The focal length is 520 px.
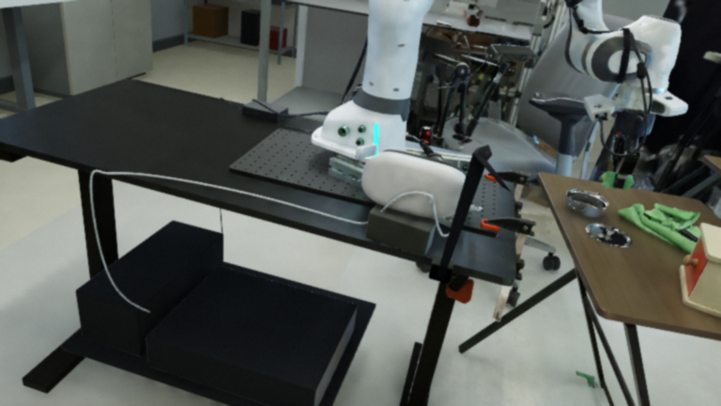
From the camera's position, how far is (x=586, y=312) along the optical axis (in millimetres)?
1602

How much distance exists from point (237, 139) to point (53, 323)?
936 millimetres

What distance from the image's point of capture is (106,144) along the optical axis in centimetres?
119.2

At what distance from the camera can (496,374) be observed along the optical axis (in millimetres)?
1722

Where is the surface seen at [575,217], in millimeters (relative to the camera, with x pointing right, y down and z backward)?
(504, 34, -1217)

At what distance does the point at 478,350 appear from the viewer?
1.818 metres

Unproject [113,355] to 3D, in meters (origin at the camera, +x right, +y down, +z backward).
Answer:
(-0.655, 0.404, -1.373)

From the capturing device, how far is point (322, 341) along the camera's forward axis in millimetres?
1370

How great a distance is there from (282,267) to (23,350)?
2.961 feet

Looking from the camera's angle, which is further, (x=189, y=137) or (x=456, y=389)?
(x=456, y=389)

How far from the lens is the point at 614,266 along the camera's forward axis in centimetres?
103.9

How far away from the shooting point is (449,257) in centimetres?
90.9

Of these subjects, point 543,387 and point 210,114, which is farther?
point 543,387

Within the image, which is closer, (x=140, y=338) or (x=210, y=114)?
(x=140, y=338)

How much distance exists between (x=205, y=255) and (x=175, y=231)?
0.148m

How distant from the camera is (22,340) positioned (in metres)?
1.591

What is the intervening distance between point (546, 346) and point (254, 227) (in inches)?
51.69
